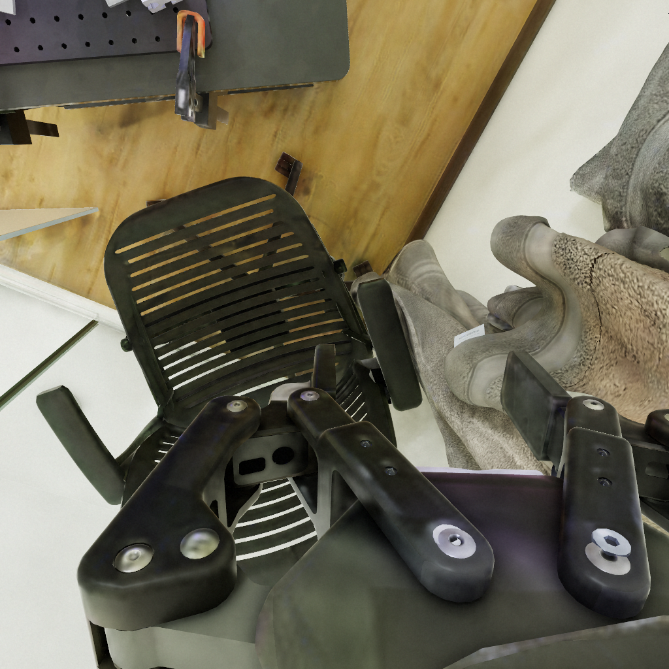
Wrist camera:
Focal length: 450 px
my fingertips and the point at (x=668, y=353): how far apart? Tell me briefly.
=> The point at (x=668, y=353) lies roughly 24.3 centimeters from the fingertips.
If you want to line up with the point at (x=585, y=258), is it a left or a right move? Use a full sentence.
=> With respect to the fingers, the point at (x=585, y=258) is located on the right.
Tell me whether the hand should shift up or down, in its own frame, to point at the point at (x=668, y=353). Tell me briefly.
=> Move the gripper down.
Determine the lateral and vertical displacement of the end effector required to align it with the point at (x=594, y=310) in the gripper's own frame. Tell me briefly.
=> You'd move 18.9 centimeters right and 4.7 centimeters down.
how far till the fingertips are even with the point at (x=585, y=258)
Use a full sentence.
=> To be level with the point at (x=585, y=258), the gripper must still advance 21.7 centimeters.
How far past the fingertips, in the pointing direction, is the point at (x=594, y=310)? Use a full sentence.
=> Along the tool axis, the point at (x=594, y=310) sits beyond the tool tip by 21.3 centimeters.
